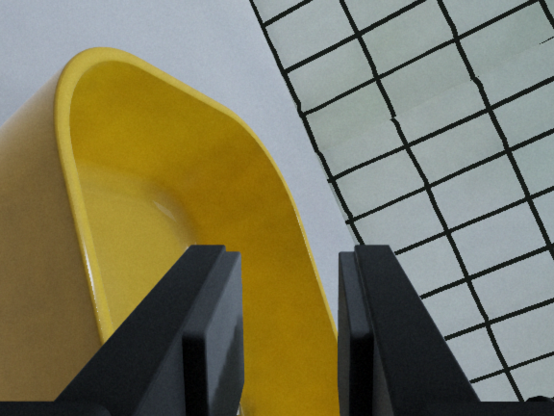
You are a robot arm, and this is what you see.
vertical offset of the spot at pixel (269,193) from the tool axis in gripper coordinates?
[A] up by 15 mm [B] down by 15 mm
B
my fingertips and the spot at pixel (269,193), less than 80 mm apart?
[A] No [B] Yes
A
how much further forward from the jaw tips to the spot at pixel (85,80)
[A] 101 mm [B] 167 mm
A
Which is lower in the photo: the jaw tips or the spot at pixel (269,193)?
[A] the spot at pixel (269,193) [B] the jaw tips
B
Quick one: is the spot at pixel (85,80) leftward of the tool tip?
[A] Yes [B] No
A
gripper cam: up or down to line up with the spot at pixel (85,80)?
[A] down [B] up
B
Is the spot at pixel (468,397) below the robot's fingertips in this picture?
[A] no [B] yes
B
